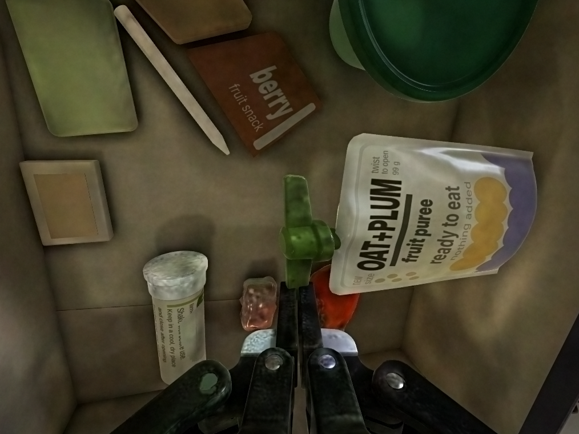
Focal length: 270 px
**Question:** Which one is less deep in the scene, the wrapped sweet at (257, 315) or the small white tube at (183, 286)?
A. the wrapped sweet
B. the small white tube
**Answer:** B. the small white tube

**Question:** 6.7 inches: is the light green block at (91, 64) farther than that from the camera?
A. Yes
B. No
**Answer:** B. No

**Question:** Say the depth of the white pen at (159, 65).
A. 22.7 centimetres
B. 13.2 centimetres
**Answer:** B. 13.2 centimetres

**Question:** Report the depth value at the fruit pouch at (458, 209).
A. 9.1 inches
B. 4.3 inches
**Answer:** B. 4.3 inches

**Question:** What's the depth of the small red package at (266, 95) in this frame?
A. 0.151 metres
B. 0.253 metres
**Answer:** A. 0.151 metres

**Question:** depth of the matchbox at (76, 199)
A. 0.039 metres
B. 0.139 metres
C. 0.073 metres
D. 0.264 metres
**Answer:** B. 0.139 metres

